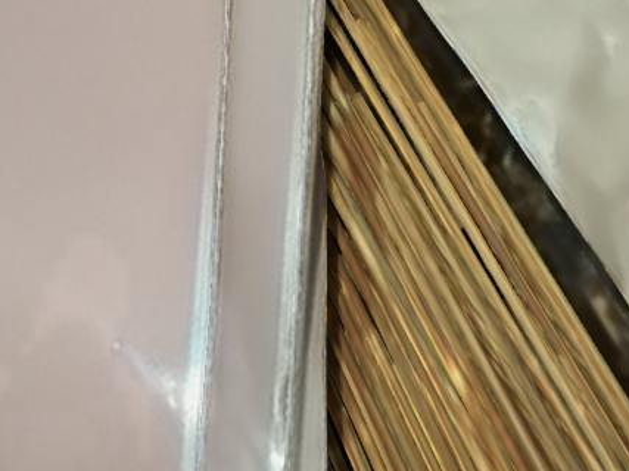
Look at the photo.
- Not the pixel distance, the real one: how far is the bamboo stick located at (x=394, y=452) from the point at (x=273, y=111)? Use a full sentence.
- The Euclidean distance from the bamboo stick located at (x=394, y=452) to the point at (x=273, y=111) measures 3.9 inches.
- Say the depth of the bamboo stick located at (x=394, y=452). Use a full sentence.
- Looking through the camera, the bamboo stick located at (x=394, y=452) is about 11.2 inches away.
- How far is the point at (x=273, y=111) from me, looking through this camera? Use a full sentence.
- The photo places the point at (x=273, y=111) at a depth of 11.5 inches.
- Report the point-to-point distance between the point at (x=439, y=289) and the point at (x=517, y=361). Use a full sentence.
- A straight line from the point at (x=439, y=289) to the point at (x=517, y=361) would be 1.2 inches long.
